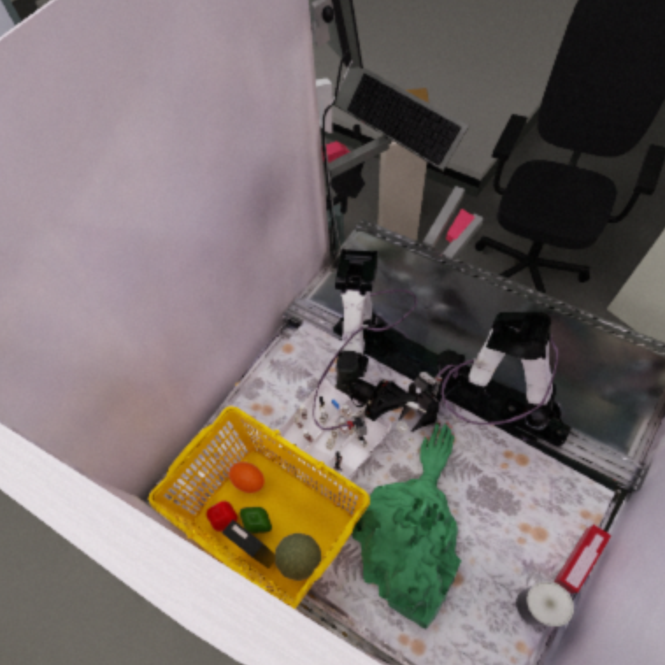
The keyboard near (x=402, y=128) lies at roughly 152.2 cm from the camera.
The green crumpled mass near (x=399, y=523) appears at a camera distance of 106.2 cm.
The estimated depth of the spot at pixel (x=367, y=376) from the camera is 146.6 cm.
Relative to the spot at pixel (x=248, y=516), the spot at pixel (x=490, y=430) is further back by 18.0 cm.
The camera sees the spot at pixel (x=411, y=637) at a depth of 96.5 cm.
